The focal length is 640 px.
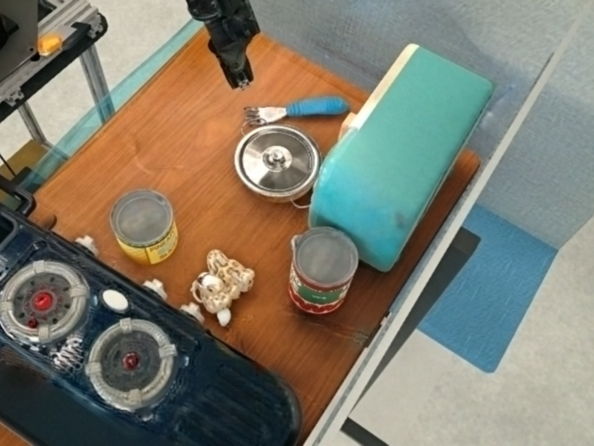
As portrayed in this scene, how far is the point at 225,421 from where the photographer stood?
0.595 meters

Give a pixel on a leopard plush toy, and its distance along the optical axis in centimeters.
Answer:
(227, 275), 67.6 centimeters

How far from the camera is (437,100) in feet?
2.105

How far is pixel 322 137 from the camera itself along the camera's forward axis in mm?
799

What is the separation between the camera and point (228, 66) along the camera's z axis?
0.603m

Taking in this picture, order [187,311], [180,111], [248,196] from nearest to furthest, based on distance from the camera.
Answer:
1. [187,311]
2. [248,196]
3. [180,111]

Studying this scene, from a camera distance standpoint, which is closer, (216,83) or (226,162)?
(226,162)

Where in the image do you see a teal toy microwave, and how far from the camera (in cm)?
(428, 128), 62.5 cm

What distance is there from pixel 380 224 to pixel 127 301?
26.6 cm

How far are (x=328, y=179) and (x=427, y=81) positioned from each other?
0.498 feet

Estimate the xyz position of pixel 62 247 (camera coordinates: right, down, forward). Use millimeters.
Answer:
(-246, 26, 662)

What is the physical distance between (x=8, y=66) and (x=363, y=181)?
1.449ft

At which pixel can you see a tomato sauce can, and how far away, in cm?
(331, 252), 64.7 cm

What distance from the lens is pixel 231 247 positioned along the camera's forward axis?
2.372 feet

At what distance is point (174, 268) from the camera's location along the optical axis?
27.83 inches

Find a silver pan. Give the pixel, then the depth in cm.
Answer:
(273, 200), 74.2 cm

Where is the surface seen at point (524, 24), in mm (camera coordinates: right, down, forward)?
(279, -243, 789)

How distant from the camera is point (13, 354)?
60.9cm

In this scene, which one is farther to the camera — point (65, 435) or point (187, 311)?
point (187, 311)

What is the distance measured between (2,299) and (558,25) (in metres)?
0.703

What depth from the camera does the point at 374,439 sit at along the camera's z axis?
4.222ft

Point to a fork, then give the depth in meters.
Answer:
(311, 105), 0.800 meters
